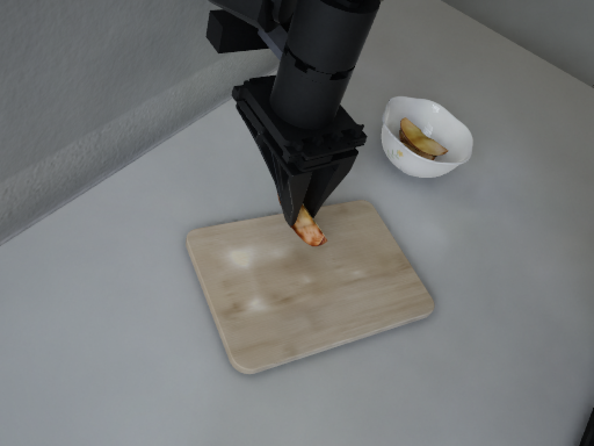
Range to point (512, 289)?
Options: 2298 millimetres | 591 millimetres | 299 millimetres | 1165 millimetres
Answer: 591 millimetres
Does the camera see the wooden cutting board at (267, 278) from a shorter distance than the apple slice at (435, 150)?
Options: Yes | No
Answer: Yes
Give the 3D distance separating the apple slice at (435, 150) and the wooden cutting board at (267, 278).
Options: 293 millimetres | 205 millimetres | 143 millimetres
Answer: 293 millimetres
Give an estimate of the distance between point (298, 277) and point (222, 249).
Options: 21 millimetres | 41 millimetres | 79 millimetres
Answer: 79 millimetres
Checking: how far is point (414, 37) from my camera right now?
Options: 1323 millimetres | 628 millimetres | 912 millimetres
Answer: 912 millimetres
please estimate depth for point (222, 249)
Options: 133 millimetres | 502 millimetres | 259 millimetres | 69 millimetres
Answer: 502 millimetres
